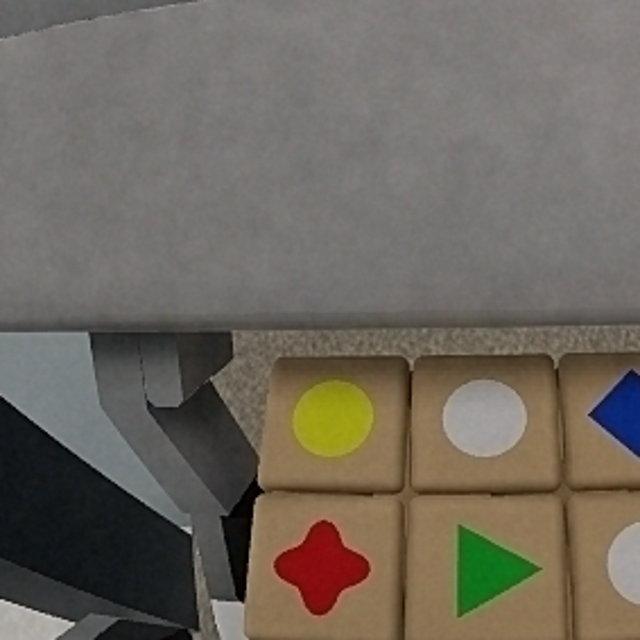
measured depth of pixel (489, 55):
6.7cm
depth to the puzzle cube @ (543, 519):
7.4cm
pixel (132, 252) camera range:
8.1cm
